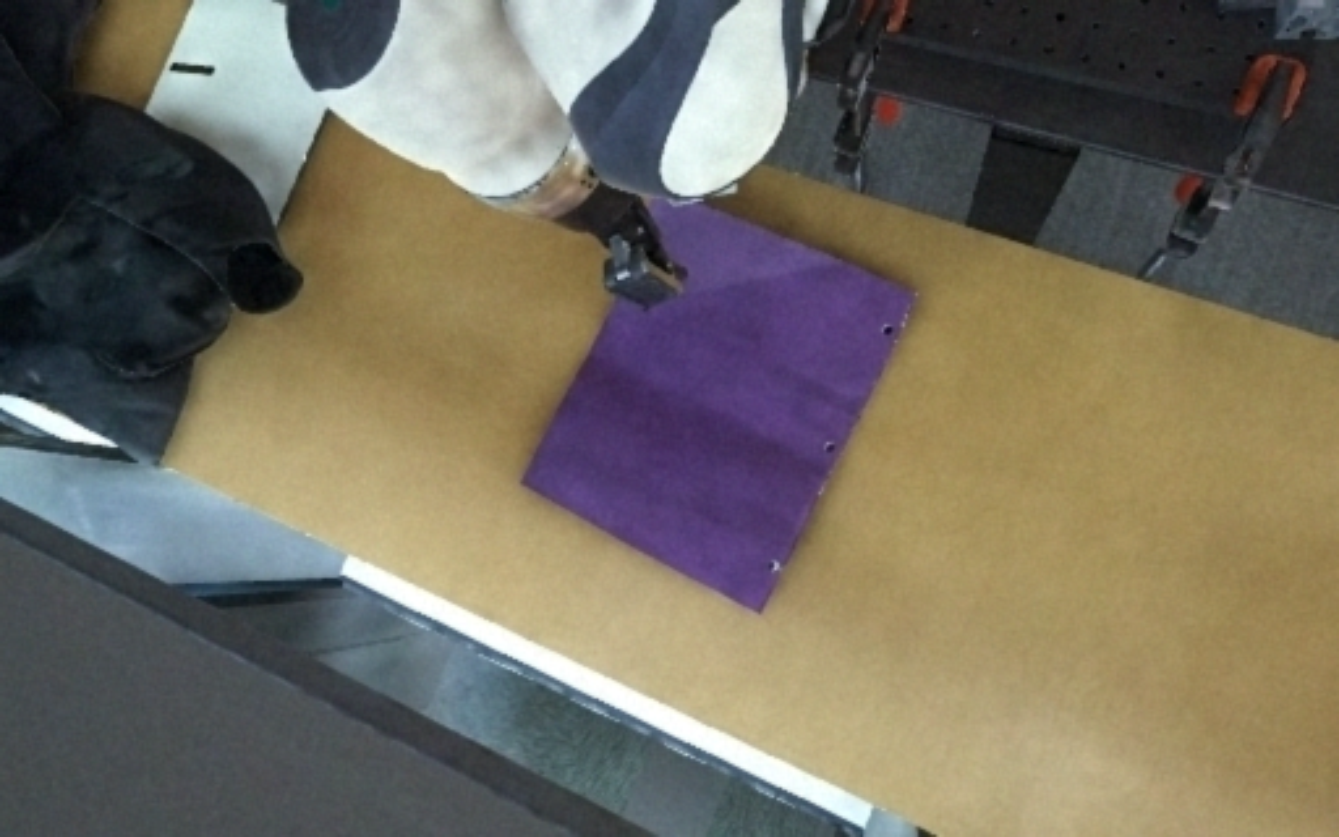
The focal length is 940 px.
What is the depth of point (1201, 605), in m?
0.703
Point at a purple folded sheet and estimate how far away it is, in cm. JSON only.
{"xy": [670, 461], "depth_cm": 79.3}
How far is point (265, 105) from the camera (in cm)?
93.9
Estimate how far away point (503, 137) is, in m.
0.442
